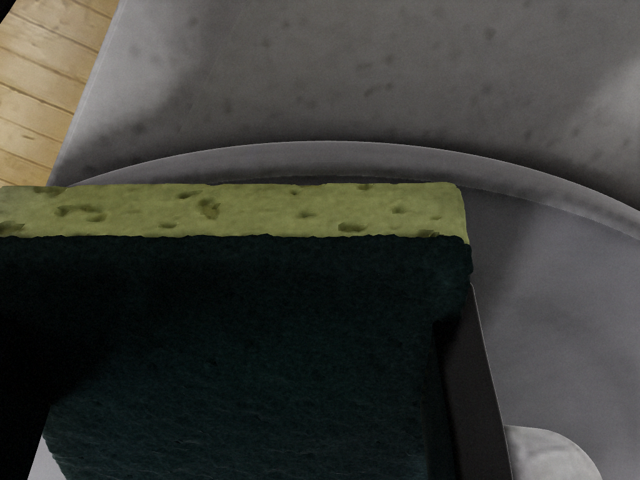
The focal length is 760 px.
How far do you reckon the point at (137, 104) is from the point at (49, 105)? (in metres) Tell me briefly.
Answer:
Approximately 1.05 m.
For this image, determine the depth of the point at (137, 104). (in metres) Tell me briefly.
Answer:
Approximately 0.15 m.
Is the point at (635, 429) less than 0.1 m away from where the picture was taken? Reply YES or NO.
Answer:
NO
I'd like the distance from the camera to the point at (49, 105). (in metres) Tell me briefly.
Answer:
Depth: 1.12 m.
